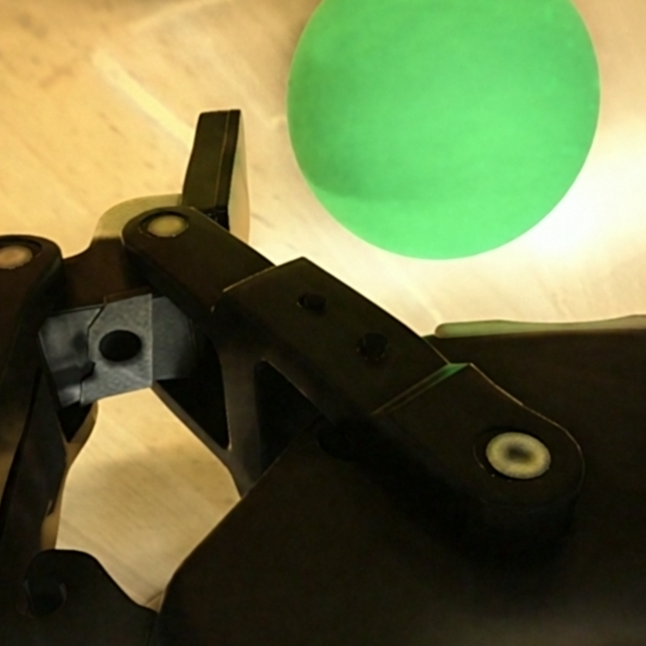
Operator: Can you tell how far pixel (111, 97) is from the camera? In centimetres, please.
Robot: 18.9
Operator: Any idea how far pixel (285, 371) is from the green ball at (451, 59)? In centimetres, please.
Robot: 7.4
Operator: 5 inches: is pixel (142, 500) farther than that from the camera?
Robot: yes
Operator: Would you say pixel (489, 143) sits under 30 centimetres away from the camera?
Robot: yes
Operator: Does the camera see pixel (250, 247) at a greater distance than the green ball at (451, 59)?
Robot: no
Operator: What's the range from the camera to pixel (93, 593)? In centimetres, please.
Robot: 7.3
